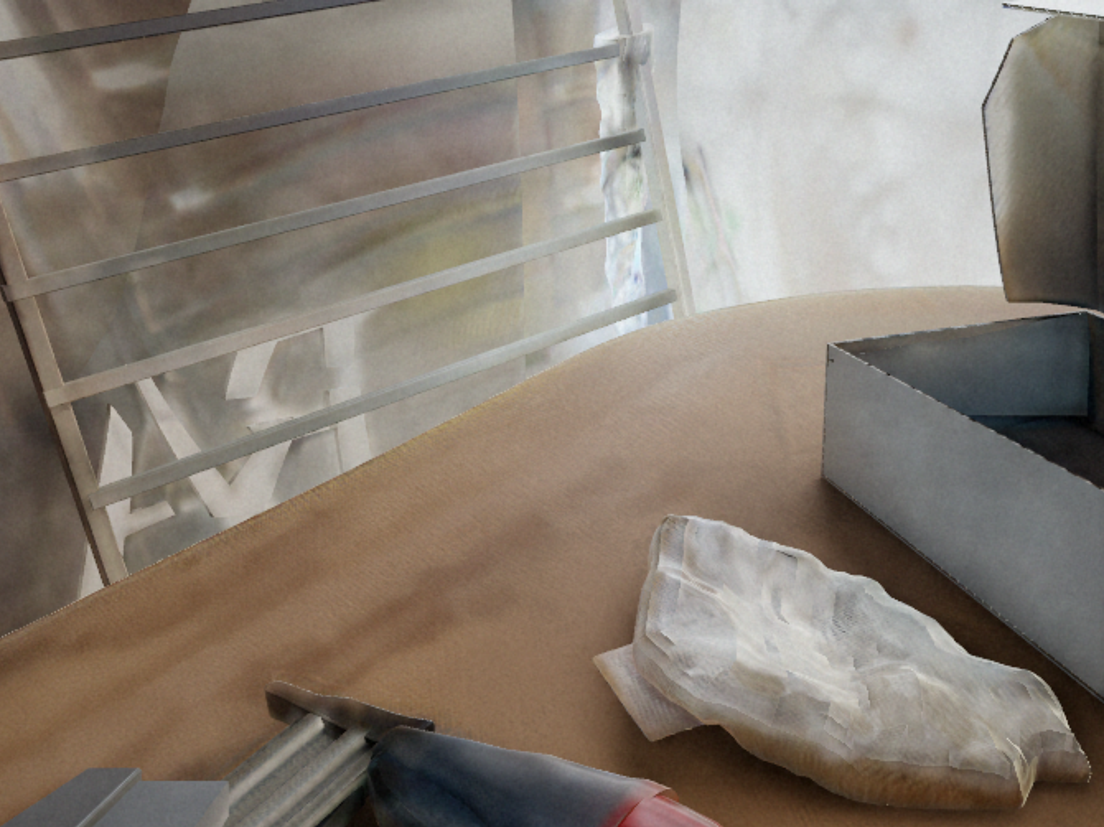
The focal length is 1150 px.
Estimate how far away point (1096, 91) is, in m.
0.663
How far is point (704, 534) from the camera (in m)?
0.597
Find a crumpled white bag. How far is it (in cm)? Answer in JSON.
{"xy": [874, 676], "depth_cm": 51.8}
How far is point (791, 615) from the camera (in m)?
0.576
